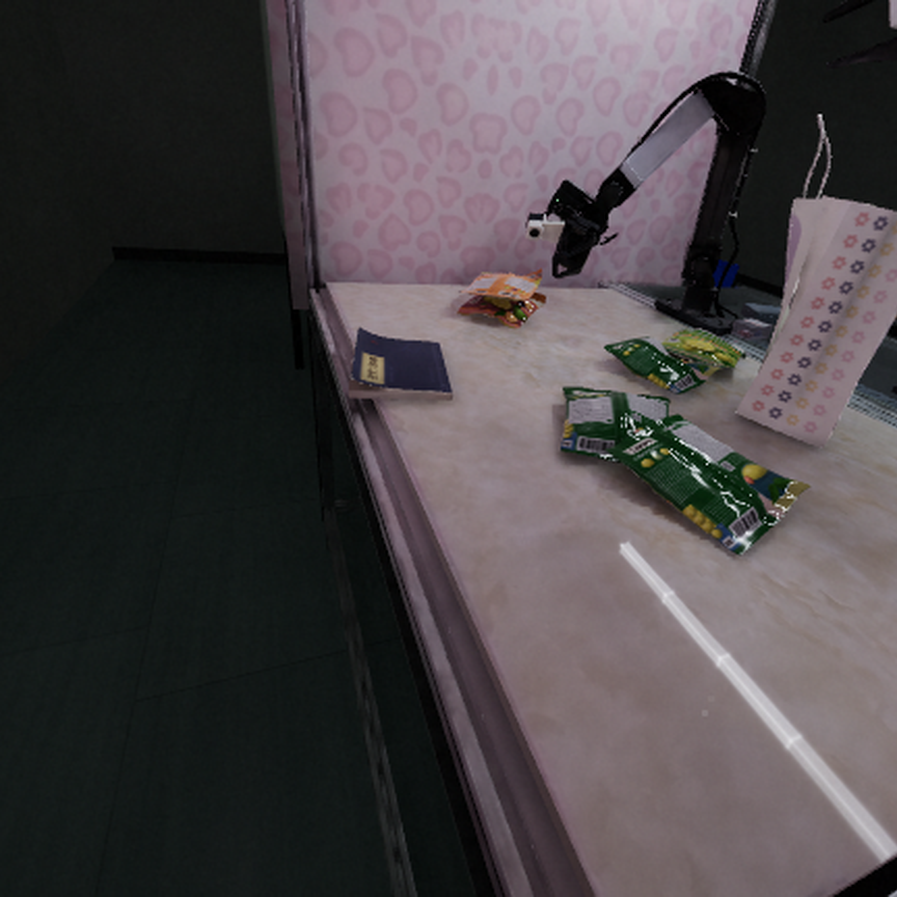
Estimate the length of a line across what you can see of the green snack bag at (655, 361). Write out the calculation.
Actual size ≈ 15.6 cm
Endpoints: (612, 342), (703, 383)
Size in the image = sqrt((703 - 612)^2 + (383 - 342)^2) = 100 px
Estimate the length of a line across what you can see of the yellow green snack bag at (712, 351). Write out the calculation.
Actual size ≈ 11.7 cm
Endpoints: (673, 334), (736, 362)
Size in the image = sqrt((736 - 673)^2 + (362 - 334)^2) = 69 px
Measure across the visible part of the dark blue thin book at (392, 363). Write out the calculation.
Actual size ≈ 13.1 cm
Endpoints: (353, 363), (446, 365)
Size in the image = sqrt((446 - 353)^2 + (365 - 363)^2) = 93 px
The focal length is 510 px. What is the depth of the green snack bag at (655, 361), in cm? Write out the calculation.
Depth = focal length * actual size / size in the image = 510 * 15.6 / 100 = 79.6 cm
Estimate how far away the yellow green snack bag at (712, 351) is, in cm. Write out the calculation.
Depth = focal length * actual size / size in the image = 510 * 11.7 / 69 = 86.5 cm
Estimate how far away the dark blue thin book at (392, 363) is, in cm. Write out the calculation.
Depth = focal length * actual size / size in the image = 510 * 13.1 / 93 = 71.8 cm
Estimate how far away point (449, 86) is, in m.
1.014
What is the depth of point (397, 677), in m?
1.137
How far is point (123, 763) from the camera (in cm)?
93.0
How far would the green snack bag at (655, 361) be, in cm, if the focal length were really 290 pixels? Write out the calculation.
Depth = focal length * actual size / size in the image = 290 * 15.6 / 100 = 45.2 cm
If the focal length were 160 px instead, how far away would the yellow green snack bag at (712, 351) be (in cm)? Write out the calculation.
Depth = focal length * actual size / size in the image = 160 * 11.7 / 69 = 27.1 cm
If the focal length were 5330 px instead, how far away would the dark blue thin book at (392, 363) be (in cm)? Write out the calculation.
Depth = focal length * actual size / size in the image = 5330 * 13.1 / 93 = 750.8 cm
